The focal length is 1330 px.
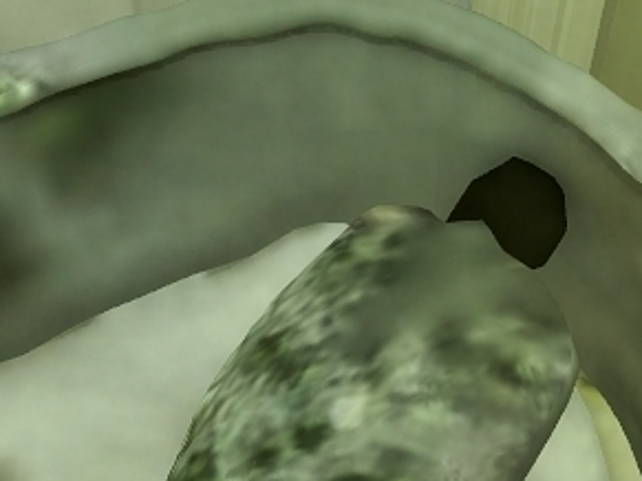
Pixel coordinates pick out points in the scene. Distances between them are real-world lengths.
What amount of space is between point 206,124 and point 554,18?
17.8cm

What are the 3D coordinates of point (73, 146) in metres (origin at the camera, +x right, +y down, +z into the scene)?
(-0.110, -0.042, 0.612)

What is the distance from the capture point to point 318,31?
608mm

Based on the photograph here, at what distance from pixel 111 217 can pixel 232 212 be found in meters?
0.068

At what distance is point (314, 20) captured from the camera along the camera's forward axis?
1.938ft

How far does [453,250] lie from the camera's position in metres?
0.551

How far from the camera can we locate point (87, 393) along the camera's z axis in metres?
0.640

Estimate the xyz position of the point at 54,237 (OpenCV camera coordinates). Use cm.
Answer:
(-12.6, -0.2, 65.1)

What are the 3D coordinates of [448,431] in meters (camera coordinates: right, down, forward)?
(0.046, 0.069, 0.477)

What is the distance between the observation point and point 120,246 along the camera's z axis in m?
0.683

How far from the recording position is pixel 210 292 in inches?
26.94

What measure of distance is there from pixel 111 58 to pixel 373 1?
0.378ft

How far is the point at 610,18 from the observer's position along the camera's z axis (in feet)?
2.242

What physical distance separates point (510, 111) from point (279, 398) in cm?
17.4

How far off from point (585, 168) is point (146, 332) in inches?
9.26

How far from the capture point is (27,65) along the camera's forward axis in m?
0.565

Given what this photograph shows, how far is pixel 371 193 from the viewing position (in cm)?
69.7
